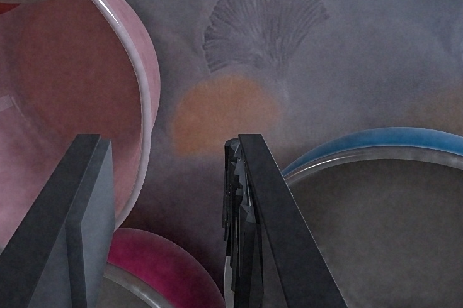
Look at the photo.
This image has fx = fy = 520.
What's the lateral misalignment of the pink patterned bowl @ (44,53) relative to the jaws, in mm? Tell me briefly. 69 millimeters to the left, roughly.
How much should the hand move up or down, in its own frame, to line up with the pink patterned bowl @ (44,53), in mm? Tell me briefly. A correction of 9 millimeters up.
What is the up/down distance the TCP must travel in the tool frame to align with the surface at (298,67), in mm? Answer in a sentence. Moving 13 millimeters up aligns it.
What lateral offset do the fingertips have to make up to be aligned with the surface at (305,50), in mm? Tell me briefly. About 56 millimeters to the right.
How far does the hand have to reach forward to get level with the surface at (305,50), in mm? Tell me briefly. Still 87 millimeters.
How far must the arm move sideways so the gripper is aligned with the surface at (298,67), in mm? Tell me briefly. Looks like 54 millimeters to the right.
how much further does the gripper need to advance to be level with the pink patterned bowl @ (44,53)
Use mm. Tell me briefly. Still 137 millimeters.
